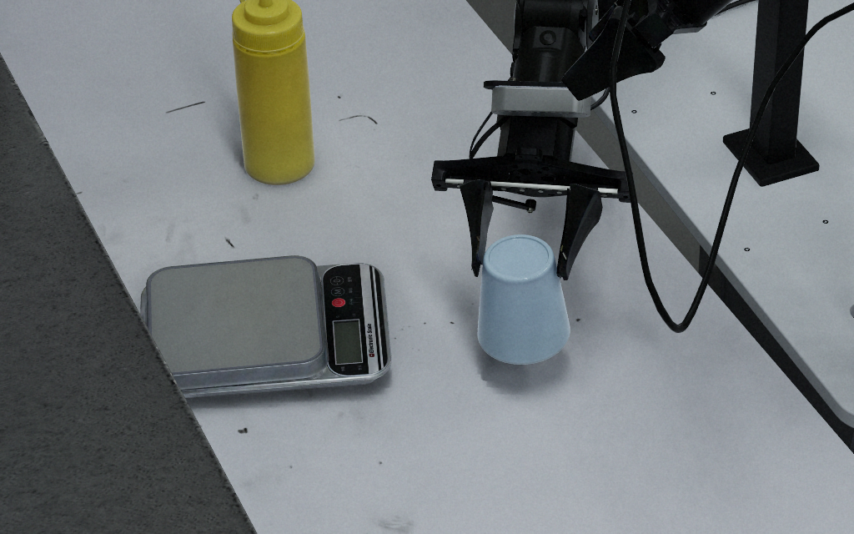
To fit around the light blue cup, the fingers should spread 0.07 m.
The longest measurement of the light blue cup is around 0.10 m.
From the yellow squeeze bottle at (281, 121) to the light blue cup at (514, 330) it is 0.34 m.
